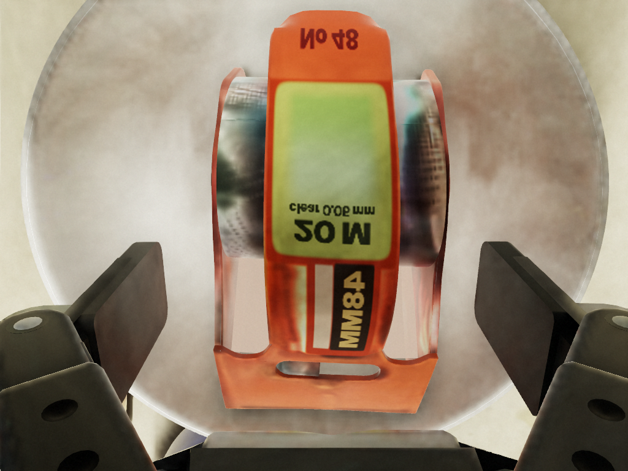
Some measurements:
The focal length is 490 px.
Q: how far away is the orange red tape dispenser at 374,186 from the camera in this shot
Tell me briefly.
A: 9.8 centimeters or so.
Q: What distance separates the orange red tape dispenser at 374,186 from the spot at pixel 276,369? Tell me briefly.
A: approx 5.8 centimeters
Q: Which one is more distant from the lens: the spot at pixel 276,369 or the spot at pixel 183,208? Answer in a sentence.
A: That would be the spot at pixel 183,208.
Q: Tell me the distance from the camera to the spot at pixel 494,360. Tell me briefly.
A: Approximately 14.3 centimeters.
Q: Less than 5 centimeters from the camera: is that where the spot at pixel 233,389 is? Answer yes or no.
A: no
